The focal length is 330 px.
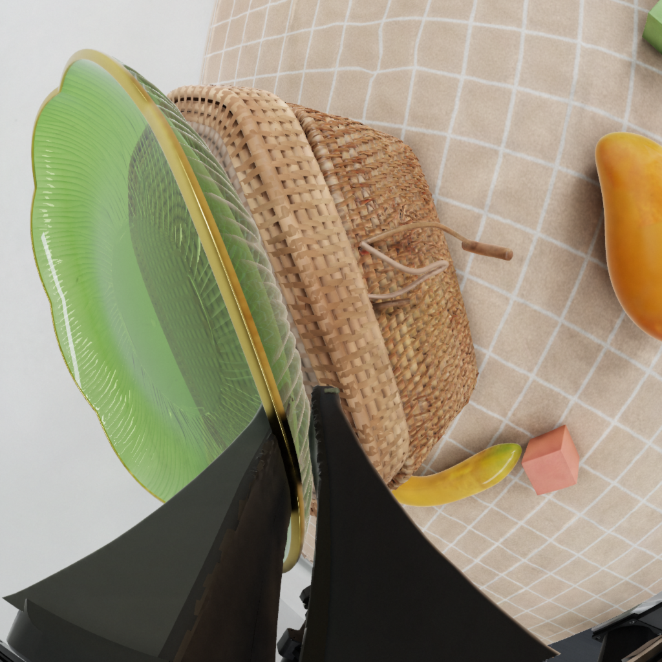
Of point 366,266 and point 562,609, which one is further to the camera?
point 562,609

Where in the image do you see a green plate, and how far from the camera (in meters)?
(119, 221), 0.136 meters

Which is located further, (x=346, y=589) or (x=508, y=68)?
(x=508, y=68)

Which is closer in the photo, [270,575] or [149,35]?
[270,575]

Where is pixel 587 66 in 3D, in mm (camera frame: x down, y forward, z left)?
(-167, 116, -161)

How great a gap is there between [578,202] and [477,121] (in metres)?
0.087

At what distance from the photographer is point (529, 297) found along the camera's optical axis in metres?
0.201

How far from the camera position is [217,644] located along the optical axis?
2.3 cm

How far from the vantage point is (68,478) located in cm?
45.6

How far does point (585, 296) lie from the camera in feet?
0.573

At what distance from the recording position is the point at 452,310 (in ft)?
0.702

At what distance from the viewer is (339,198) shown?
5.61 inches

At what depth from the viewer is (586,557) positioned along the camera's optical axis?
0.673 ft

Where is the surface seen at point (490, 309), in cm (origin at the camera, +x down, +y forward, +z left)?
(-1.6, 22.3, -11.6)

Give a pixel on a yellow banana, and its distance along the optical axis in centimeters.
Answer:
(463, 474), 24.3 centimeters

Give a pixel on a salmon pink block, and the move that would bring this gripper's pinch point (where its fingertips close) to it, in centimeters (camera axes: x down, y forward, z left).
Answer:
(555, 451), offset (5.9, 10.1, -16.3)

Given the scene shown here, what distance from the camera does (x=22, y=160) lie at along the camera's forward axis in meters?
0.236

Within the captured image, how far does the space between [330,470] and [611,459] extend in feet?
0.884

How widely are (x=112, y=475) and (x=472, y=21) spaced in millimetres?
864

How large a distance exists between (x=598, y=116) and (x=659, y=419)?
211 mm
